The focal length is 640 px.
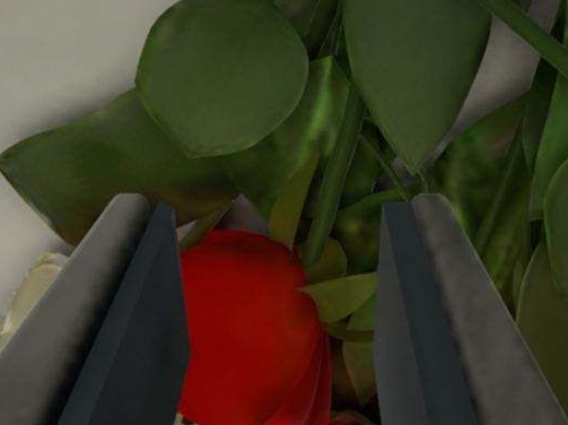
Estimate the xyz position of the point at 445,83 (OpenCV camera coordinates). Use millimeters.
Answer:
(36, -29, 141)

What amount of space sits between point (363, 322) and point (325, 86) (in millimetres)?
64

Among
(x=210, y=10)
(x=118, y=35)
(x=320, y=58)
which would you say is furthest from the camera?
(x=118, y=35)

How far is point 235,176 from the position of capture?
17.0cm

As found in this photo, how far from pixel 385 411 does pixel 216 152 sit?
90 mm

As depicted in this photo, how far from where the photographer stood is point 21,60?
18.4 cm

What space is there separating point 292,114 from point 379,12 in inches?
1.39

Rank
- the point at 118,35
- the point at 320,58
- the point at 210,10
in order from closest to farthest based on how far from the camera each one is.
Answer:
1. the point at 210,10
2. the point at 320,58
3. the point at 118,35

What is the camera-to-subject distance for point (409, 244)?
0.195 feet

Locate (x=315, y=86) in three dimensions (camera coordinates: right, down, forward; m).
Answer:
(0.008, -0.031, 0.159)

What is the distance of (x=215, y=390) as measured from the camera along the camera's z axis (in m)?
0.16

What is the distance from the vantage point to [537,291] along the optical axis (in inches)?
6.03

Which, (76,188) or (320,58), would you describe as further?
(76,188)

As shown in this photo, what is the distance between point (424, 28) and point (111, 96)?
3.67 inches

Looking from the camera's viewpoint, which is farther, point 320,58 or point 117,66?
point 117,66

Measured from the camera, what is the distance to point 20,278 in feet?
0.74

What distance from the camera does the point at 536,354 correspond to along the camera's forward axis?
0.16 m

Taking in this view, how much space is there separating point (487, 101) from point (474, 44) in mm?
37

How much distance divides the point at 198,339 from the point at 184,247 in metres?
0.04

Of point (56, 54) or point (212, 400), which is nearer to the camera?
point (212, 400)

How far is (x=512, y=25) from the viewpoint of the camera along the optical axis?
130 mm

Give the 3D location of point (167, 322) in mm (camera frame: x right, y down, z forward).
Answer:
(-12, 11, 65)

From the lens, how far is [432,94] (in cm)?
14.2
